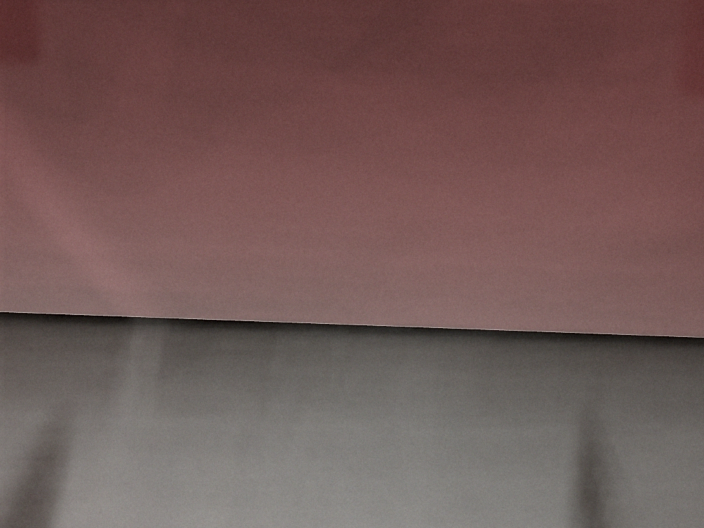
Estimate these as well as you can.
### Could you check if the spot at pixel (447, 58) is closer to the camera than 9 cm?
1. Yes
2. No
1

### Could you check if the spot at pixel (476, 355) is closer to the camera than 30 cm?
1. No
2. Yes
2

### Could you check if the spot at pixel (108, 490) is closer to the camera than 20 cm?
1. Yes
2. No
1

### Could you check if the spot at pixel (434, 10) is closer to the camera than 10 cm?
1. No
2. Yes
2

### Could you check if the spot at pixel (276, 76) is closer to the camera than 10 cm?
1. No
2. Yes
2

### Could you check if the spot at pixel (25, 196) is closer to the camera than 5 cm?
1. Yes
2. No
2

